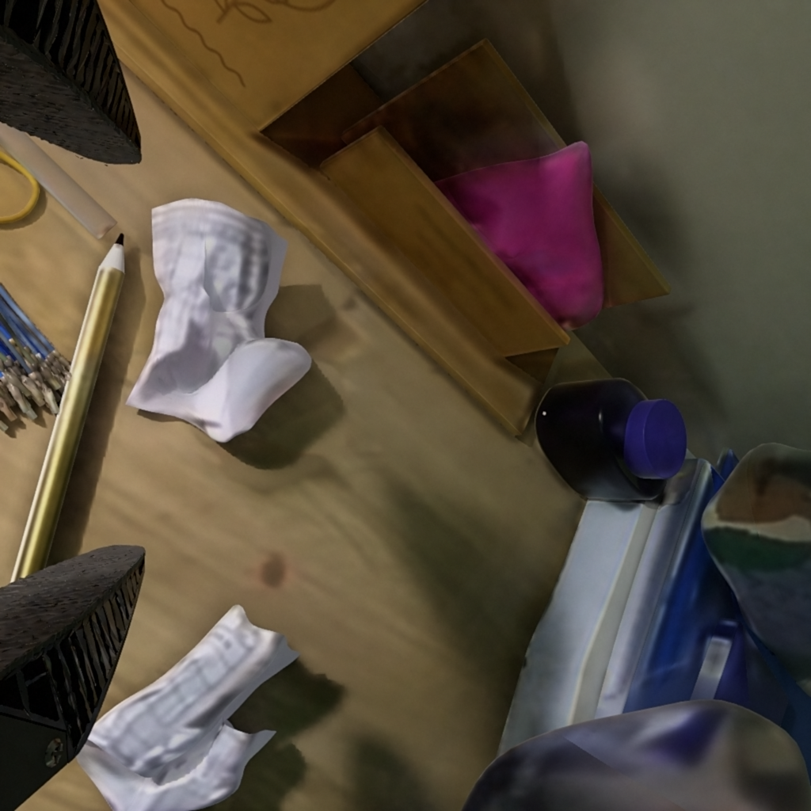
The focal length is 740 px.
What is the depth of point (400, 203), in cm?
30.3
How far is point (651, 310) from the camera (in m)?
0.374
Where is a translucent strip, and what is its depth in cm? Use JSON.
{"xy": [34, 154], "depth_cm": 23.6}
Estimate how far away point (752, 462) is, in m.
0.343
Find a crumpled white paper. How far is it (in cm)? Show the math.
Pixel: (209, 332)
Edge pixels: (210, 437), (241, 213)
Size in pixels = √((241 - 210)² + (437 - 213)²) = 226 px
Actual size ≈ 8.1 cm
Distance from the camera = focal length · actual size / size in pixels = 740 · 8.1 / 226 = 26.5 cm
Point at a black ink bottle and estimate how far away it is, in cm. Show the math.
Pixel: (564, 432)
Edge pixels: (582, 381), (612, 498)
Size in pixels = √((612 - 582)² + (498 - 381)²) = 121 px
Actual size ≈ 6.5 cm
Distance from the camera = focal length · actual size / size in pixels = 740 · 6.5 / 121 = 39.8 cm
